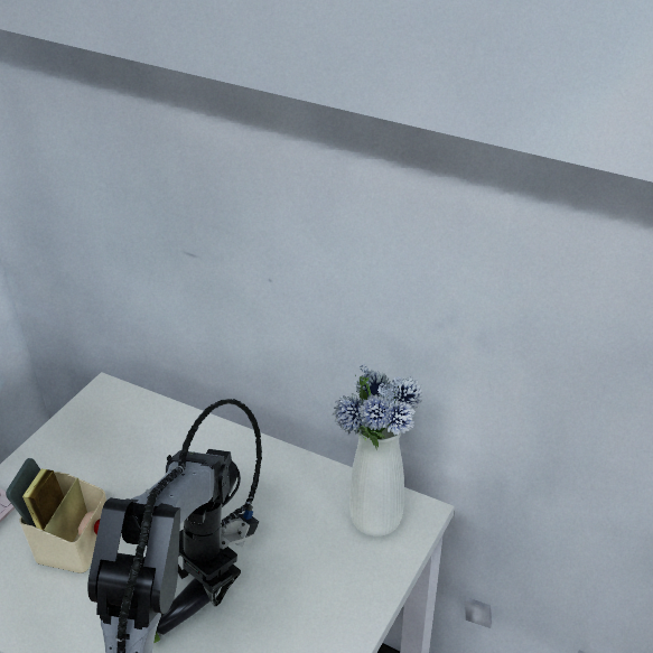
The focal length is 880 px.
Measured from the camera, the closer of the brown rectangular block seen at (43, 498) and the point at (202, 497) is the point at (202, 497).
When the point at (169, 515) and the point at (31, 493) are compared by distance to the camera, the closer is the point at (169, 515).
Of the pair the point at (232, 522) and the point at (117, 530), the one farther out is the point at (232, 522).
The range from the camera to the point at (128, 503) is 1.05 m.
